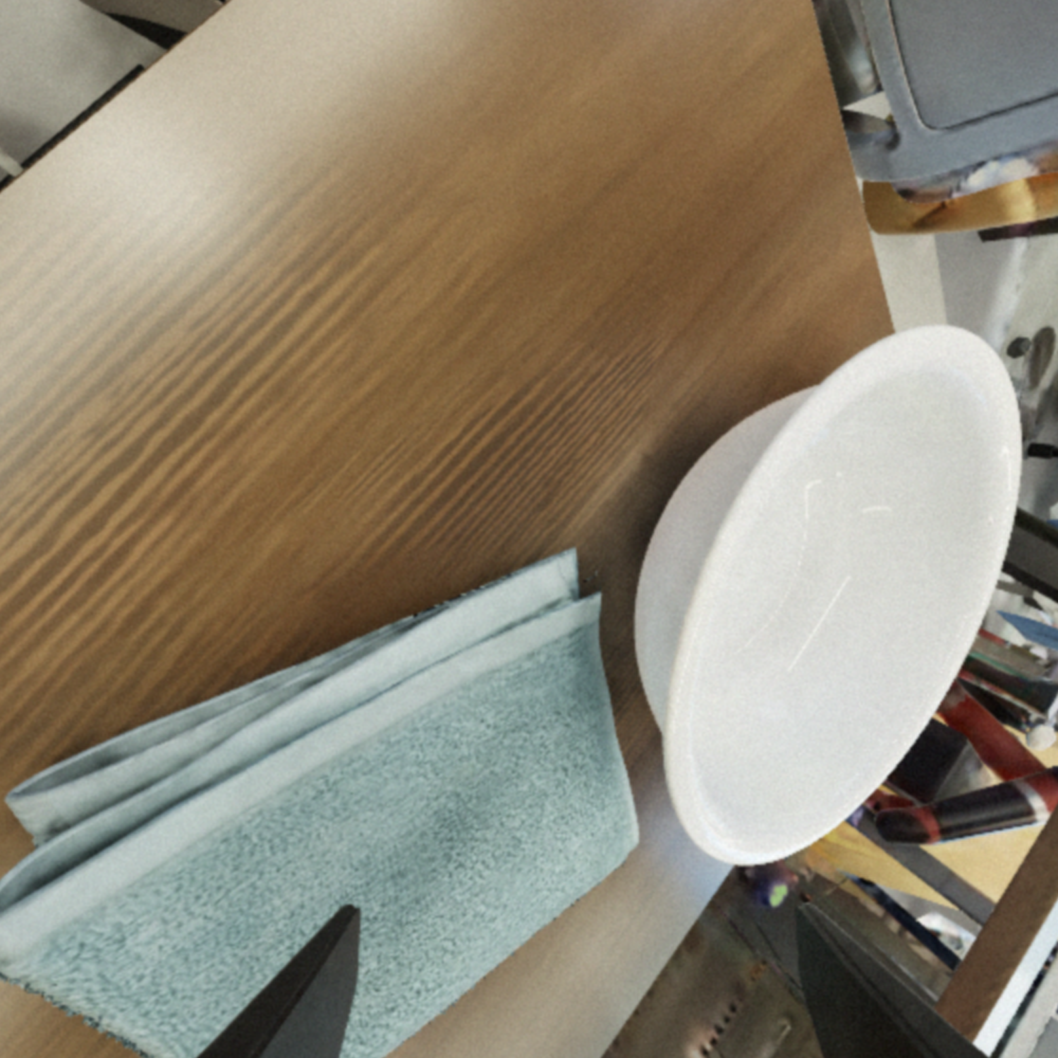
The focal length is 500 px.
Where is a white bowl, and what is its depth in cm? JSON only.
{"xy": [804, 524], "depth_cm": 26.2}
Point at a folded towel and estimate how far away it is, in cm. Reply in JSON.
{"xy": [431, 776], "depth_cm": 16.8}
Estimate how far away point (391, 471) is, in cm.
15.3
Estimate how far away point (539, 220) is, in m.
0.155
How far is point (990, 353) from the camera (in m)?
0.175
